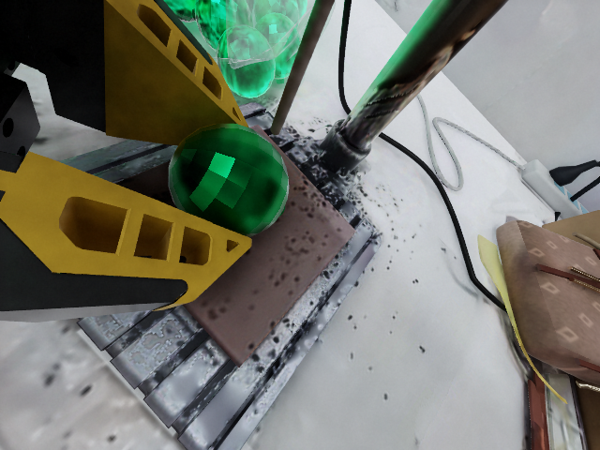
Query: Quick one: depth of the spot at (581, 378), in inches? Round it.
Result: 8 inches
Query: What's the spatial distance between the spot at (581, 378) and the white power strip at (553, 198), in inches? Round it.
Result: 16 inches
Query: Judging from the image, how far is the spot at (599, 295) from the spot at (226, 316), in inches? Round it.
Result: 15 inches
